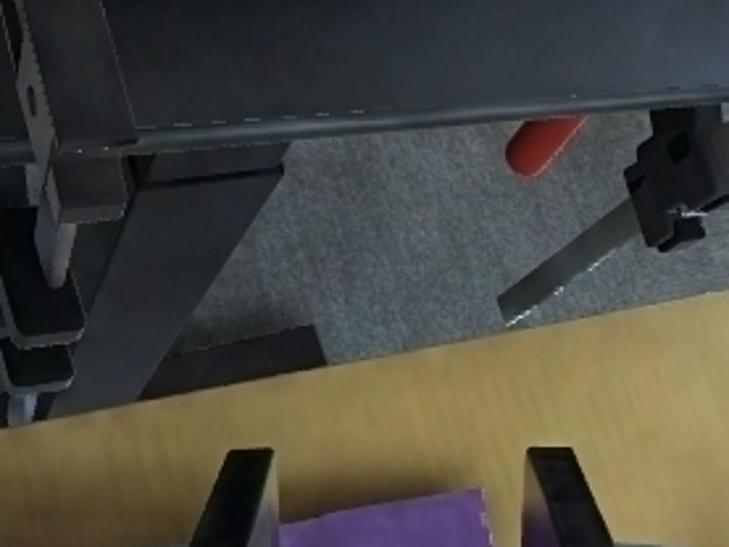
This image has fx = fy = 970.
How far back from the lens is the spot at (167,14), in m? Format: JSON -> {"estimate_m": 0.265}
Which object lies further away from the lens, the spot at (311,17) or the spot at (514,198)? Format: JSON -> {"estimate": "spot at (514,198)"}
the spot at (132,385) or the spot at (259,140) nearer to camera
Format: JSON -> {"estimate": "spot at (259,140)"}
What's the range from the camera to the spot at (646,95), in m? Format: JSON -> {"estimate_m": 0.336}
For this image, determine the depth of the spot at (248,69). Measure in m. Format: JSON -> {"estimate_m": 0.268}
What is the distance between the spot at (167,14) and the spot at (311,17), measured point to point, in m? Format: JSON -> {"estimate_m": 0.042}
